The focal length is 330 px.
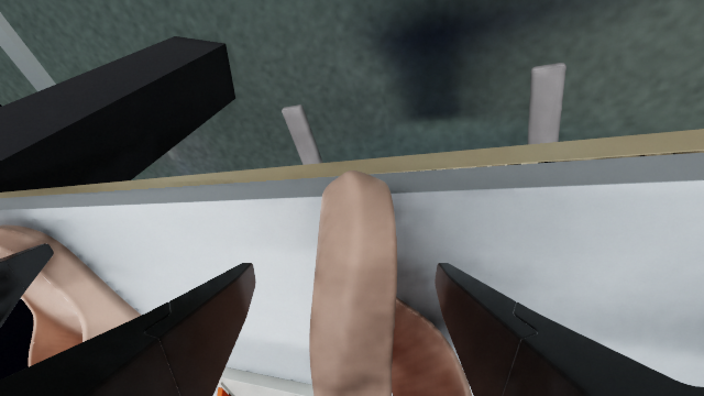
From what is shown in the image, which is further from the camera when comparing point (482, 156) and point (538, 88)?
point (538, 88)

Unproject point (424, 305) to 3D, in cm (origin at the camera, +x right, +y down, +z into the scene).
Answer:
(4.7, 7.0, 21.7)

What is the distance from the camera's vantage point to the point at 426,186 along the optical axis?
0.164 meters

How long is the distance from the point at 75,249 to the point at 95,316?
0.070 m

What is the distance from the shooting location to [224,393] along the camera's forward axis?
15.88 inches

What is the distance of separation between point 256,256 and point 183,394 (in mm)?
150

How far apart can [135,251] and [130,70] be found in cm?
54.6

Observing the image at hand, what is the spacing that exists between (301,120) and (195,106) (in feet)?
0.828

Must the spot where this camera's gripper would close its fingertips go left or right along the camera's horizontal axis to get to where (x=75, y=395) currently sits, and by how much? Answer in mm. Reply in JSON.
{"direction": "left", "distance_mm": 44}

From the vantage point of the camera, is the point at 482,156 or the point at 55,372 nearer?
the point at 55,372

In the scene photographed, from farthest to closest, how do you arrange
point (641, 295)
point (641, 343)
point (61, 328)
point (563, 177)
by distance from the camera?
point (61, 328) > point (641, 343) > point (641, 295) > point (563, 177)

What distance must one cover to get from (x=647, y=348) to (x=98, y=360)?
0.833ft

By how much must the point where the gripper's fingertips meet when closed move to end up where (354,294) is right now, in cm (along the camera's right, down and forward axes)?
(0.3, 0.0, -3.4)

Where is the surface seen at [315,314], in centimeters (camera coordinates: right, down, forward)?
(-1.1, 3.5, 9.9)

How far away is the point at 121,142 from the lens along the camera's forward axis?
1.916 ft

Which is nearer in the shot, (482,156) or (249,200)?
(482,156)

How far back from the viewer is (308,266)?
223 mm

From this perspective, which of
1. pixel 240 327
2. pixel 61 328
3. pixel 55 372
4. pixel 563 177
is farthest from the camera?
pixel 61 328

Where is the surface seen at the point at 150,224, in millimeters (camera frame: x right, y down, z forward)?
(-146, 19, 241)

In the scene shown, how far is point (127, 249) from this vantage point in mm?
273

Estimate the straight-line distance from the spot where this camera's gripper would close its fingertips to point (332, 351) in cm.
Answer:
3.6

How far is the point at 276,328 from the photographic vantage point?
29.3cm

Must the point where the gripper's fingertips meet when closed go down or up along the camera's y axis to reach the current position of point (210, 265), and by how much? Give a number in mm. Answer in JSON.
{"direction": "down", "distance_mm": 24}

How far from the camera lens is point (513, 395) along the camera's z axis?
78mm

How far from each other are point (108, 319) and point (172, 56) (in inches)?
23.72

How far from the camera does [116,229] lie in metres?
0.258

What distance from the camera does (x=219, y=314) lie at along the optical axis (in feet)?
0.324
